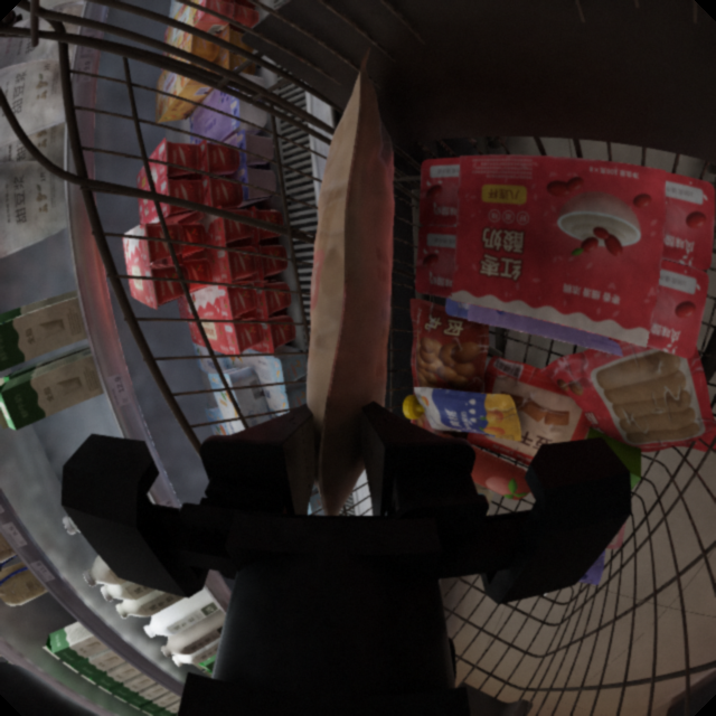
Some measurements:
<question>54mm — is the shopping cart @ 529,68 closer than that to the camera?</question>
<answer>No</answer>
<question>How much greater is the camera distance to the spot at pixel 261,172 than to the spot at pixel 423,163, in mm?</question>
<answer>232mm</answer>
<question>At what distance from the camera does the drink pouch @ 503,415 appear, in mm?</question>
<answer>332mm</answer>
